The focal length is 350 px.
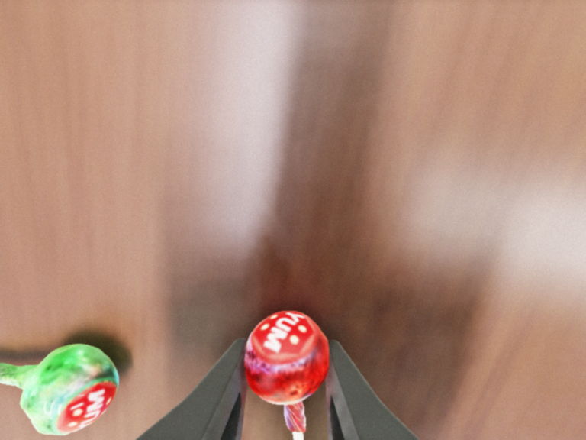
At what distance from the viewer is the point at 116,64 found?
0.091m

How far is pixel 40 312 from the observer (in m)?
0.119

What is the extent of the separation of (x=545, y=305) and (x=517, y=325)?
11 millimetres

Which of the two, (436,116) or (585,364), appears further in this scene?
(585,364)

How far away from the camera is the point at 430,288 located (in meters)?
0.112

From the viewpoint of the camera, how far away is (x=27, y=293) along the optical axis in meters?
0.116

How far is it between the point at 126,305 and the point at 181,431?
0.220 feet

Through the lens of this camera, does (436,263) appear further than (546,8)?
Yes

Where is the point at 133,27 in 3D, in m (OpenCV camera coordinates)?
(-0.040, -0.049, 0.088)

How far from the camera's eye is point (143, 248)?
10.9cm

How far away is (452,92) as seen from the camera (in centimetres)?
9.2

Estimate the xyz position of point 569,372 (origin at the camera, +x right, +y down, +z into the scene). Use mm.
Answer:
(99, 54, 123)

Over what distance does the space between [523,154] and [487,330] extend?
60mm

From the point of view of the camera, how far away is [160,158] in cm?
9.9

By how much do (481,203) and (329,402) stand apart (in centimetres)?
7.2

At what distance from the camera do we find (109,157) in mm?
100
